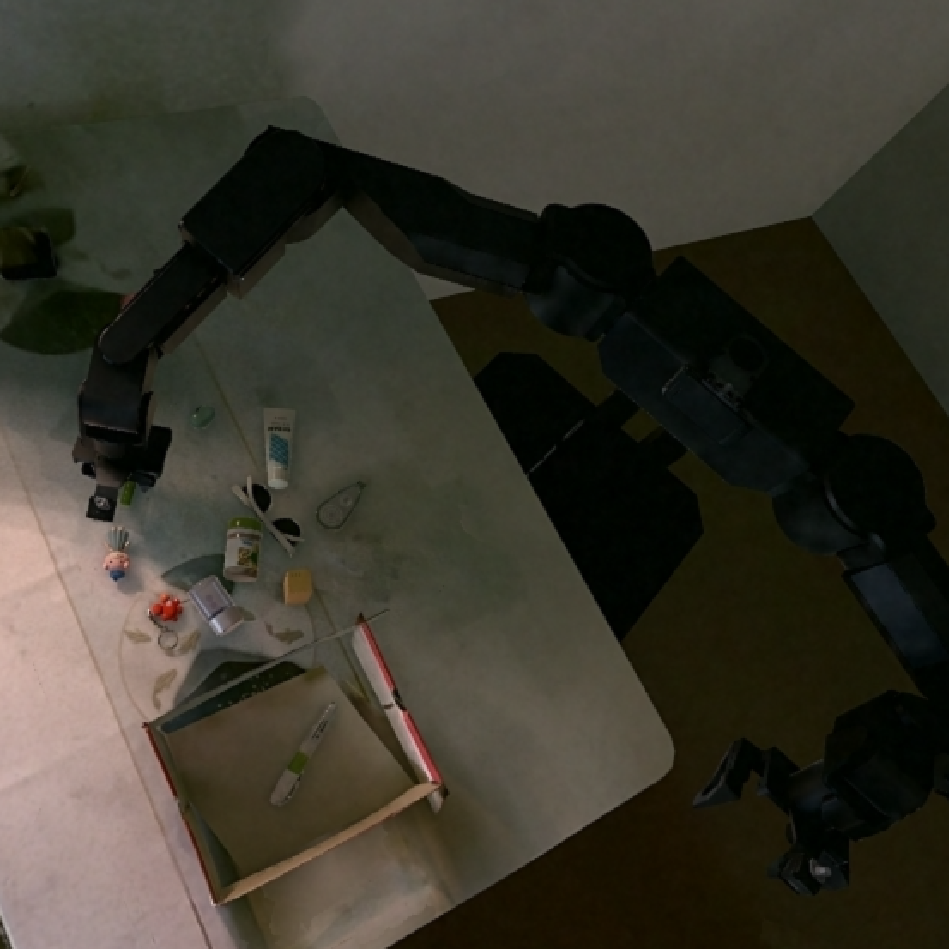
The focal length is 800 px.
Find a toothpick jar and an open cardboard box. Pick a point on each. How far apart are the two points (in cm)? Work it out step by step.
Toothpick jar: pixel (247, 565), depth ≈ 99.9 cm
Open cardboard box: pixel (244, 819), depth ≈ 94.3 cm
Difference in the image plane ≈ 29.4 cm
Depth difference = 99.9 - 94.3 = 5.6 cm
Distance = √(difference in the image plane² + depth difference²) = √(29.4² + 5.6²) = 29.9 cm
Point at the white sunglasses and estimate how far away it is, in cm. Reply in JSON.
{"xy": [289, 532], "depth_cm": 106.0}
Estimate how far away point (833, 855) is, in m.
0.760
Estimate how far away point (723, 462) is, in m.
0.946
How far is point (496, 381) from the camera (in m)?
1.793
